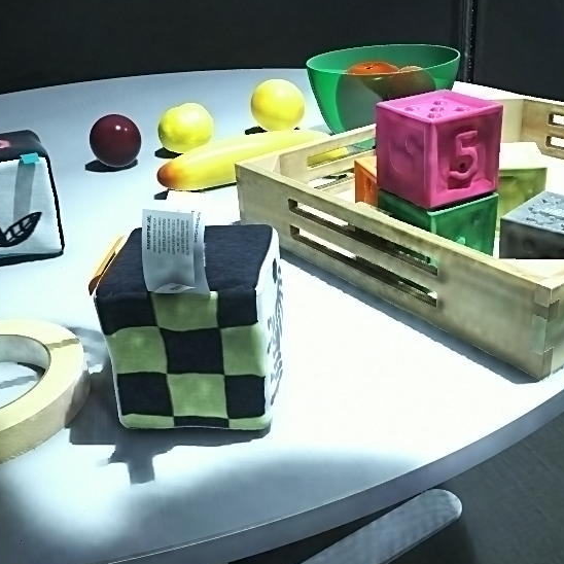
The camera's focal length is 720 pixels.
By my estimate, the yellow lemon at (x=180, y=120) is 72.5 cm from the camera.
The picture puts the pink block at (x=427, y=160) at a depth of 40.1 cm.
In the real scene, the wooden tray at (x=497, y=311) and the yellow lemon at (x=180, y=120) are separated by 45.3 cm, point to point.
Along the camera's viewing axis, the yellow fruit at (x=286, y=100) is 76.1 cm out.
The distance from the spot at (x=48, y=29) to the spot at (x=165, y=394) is 108.4 cm.
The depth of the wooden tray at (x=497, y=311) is 36.6 cm.
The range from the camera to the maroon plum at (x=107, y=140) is 69.8 cm.
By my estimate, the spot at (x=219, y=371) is 32.0 cm from the camera.
